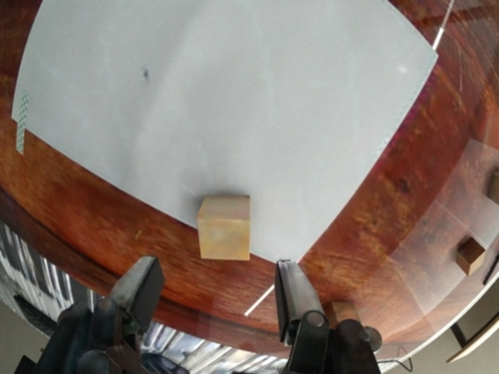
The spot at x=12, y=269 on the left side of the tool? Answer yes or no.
Yes.
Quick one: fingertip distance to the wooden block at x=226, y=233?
Roughly 18 mm.
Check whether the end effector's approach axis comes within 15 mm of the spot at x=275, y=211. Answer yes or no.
No.
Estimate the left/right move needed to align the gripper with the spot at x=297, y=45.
That's 44 mm to the right.
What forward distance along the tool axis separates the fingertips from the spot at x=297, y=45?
Around 45 mm forward.
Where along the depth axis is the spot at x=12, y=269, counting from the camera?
I'd say 211 mm.
